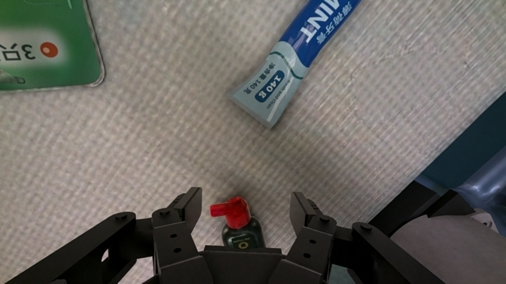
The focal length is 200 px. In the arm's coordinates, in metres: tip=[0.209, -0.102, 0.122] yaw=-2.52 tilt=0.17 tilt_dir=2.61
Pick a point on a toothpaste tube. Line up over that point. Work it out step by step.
Toothpaste tube: at (263, 98)
Going straight down, the gripper lands at: (243, 160)
Offset right in the image ≈ 0.015 m
Offset up in the image ≈ 0.071 m
Image right, in the arm's axes = (cos(yaw), sin(yaw)) = (cos(-2.52), sin(-2.52)) = (-0.813, -0.582)
Image up, in the arm's axes = (-sin(yaw), cos(yaw)) = (0.582, -0.813)
Move = offset right × image right + offset up × image up = 0.015 × (-0.813, -0.582) + 0.071 × (0.582, -0.813) = (0.029, -0.066) m
New position = tip + move = (0.209, -0.102) + (0.029, -0.066) = (0.238, -0.168) m
Length of the move = √(0.029² + (-0.066)²) = 0.072 m
Lined up before the move (within 0.02 m)? 0.072 ≥ 0.02, so no
